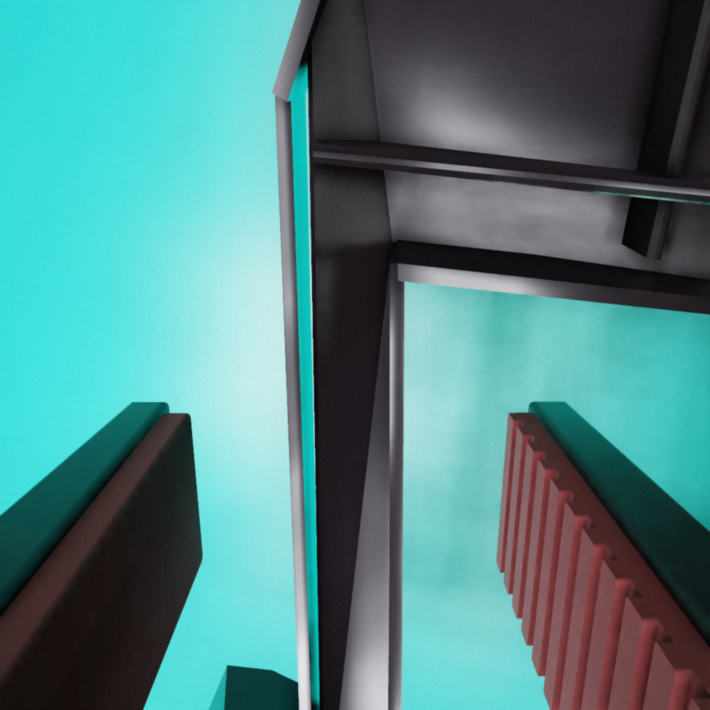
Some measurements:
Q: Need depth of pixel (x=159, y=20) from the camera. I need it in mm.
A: ~106 mm
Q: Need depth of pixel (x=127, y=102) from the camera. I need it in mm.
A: ~113 mm
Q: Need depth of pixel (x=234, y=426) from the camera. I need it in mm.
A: ~133 mm
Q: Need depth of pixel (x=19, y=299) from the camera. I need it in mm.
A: ~136 mm
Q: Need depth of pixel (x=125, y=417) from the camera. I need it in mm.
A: ~68 mm
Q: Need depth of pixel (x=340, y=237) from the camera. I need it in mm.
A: ~61 mm
